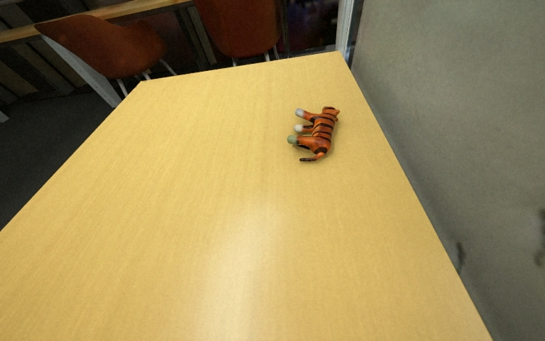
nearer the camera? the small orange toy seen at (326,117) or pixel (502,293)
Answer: pixel (502,293)
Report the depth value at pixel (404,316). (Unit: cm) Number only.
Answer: 11.3
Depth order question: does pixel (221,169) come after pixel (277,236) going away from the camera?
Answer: Yes.
